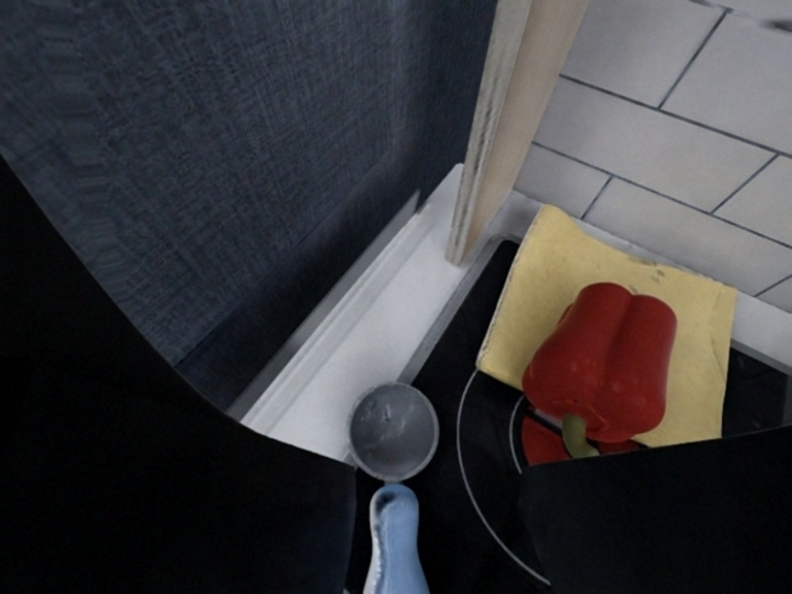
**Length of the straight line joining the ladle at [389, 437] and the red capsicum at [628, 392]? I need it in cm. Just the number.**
9.3

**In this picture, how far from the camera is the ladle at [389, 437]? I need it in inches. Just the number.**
6.2

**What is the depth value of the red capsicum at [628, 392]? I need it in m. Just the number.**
0.119

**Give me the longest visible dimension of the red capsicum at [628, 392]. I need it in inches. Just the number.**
2.5

